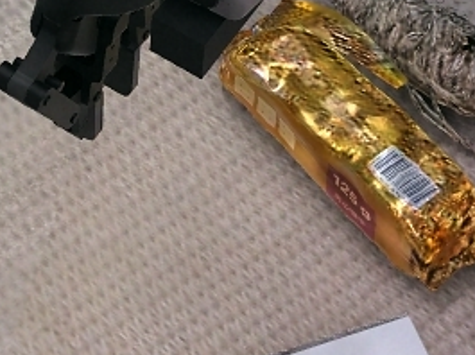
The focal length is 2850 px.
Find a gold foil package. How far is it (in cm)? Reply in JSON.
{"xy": [364, 133], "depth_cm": 156.4}
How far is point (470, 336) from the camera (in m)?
1.558
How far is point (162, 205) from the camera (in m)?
1.599
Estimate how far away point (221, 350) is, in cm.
155.4
